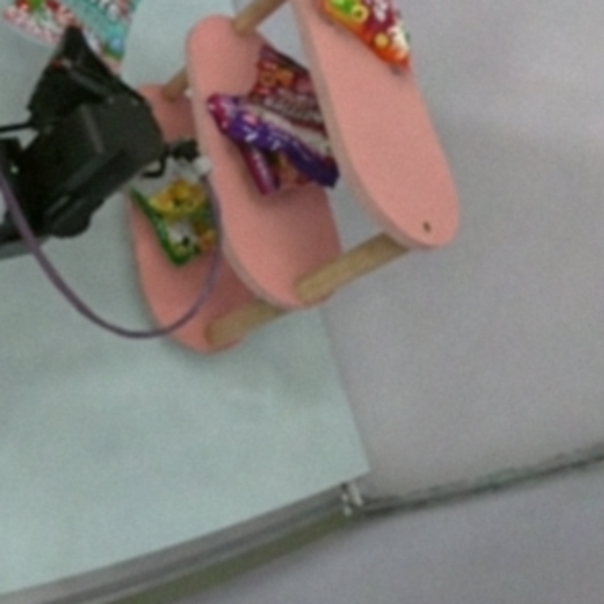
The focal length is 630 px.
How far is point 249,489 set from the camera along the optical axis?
30.59 inches

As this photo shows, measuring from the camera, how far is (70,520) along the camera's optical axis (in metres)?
0.60

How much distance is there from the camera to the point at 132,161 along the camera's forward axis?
15.46 inches

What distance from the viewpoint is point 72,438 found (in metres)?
0.64

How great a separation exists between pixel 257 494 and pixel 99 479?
22.0 centimetres

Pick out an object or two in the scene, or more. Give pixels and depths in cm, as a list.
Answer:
- teal candy bag (79, 1): 53.6 cm

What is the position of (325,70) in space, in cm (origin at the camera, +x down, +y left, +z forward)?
(-21.0, -1.9, 54.3)

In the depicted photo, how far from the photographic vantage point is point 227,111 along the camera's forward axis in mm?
673

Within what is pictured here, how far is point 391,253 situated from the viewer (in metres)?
0.59

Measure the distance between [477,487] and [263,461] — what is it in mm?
289

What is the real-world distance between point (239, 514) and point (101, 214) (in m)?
0.41

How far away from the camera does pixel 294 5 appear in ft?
1.86

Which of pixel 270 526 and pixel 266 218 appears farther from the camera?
pixel 270 526

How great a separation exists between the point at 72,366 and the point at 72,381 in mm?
16

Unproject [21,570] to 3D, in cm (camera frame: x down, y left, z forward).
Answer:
(27.0, 27.8, 54.3)

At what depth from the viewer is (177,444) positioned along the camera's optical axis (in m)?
0.73

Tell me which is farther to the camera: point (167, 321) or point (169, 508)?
point (167, 321)

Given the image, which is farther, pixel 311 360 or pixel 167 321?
pixel 311 360
